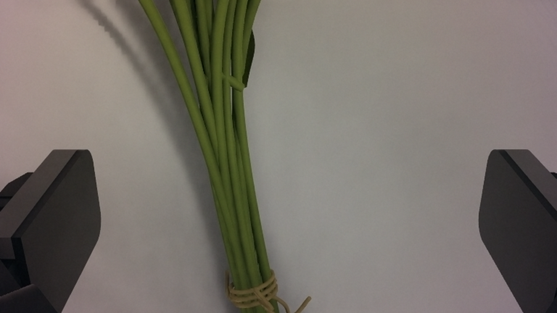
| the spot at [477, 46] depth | 0.320 meters |
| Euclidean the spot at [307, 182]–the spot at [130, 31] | 0.109 meters |
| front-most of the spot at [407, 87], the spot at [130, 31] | The spot at [130, 31] |
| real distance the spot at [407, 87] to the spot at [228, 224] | 0.124 meters |
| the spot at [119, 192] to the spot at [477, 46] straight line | 0.202 meters |
